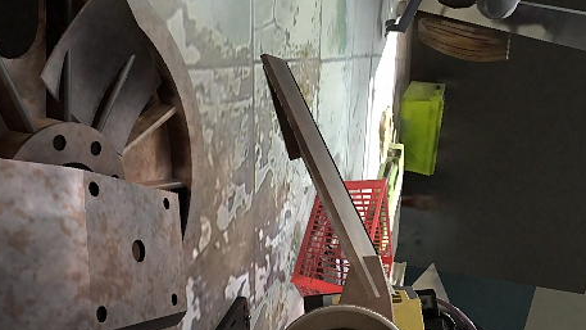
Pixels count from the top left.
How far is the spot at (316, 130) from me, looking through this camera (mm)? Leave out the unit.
229

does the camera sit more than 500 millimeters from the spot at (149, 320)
no

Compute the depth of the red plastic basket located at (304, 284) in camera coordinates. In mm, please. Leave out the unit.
860

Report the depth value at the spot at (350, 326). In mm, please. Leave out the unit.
84

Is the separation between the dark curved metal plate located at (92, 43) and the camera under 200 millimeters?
no

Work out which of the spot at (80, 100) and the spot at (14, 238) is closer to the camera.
spot at (14, 238)

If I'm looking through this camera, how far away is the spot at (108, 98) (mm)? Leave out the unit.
336

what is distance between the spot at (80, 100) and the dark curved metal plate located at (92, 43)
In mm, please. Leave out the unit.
38

